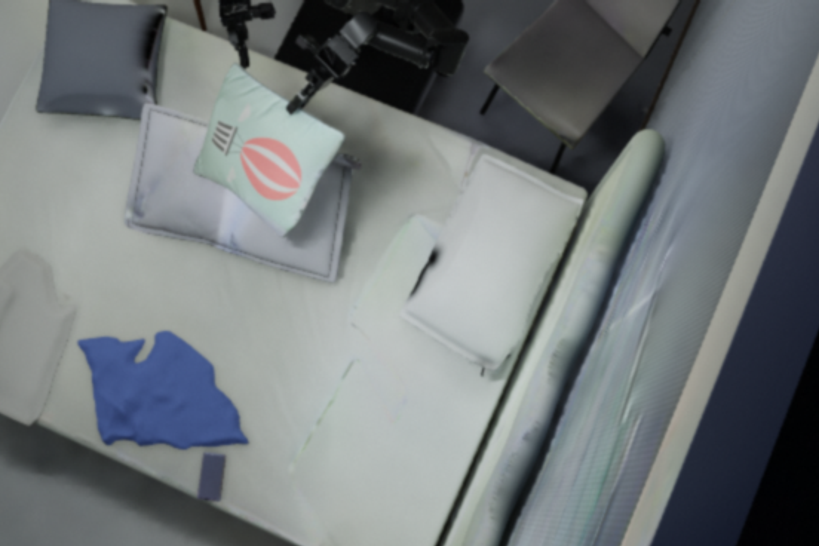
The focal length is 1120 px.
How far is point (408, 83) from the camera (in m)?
4.25
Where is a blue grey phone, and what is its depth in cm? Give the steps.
Location: (209, 479)
Endpoints: (208, 499), (215, 452)
Apparent size = √((215 - 208)² + (499 - 452)²) = 48 px
Physical size ≈ 15.4 cm
Distance from the camera = focal length × physical size / apparent size = 1120 × 15.4 / 48 = 359.3 cm
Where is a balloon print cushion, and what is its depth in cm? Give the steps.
Location: (260, 132)
Endpoints: (210, 118), (315, 187)
Apparent size = √((315 - 210)² + (187 - 118)²) = 126 px
Physical size ≈ 39.2 cm
Distance from the camera = focal length × physical size / apparent size = 1120 × 39.2 / 126 = 348.4 cm
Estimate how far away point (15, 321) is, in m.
3.77
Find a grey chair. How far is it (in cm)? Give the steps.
Location: (614, 42)
Endpoints: (535, 20), (619, 90)
Apparent size = √((619 - 535)² + (90 - 20)²) = 109 px
Physical size ≈ 40.0 cm
Distance from the camera = focal length × physical size / apparent size = 1120 × 40.0 / 109 = 411.0 cm
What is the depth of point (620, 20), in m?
4.03
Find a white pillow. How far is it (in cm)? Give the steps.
Location: (494, 232)
Endpoints: (448, 348), (535, 177)
Apparent size = √((535 - 448)² + (348 - 177)²) = 192 px
Physical size ≈ 67.0 cm
Distance from the camera = focal length × physical size / apparent size = 1120 × 67.0 / 192 = 390.8 cm
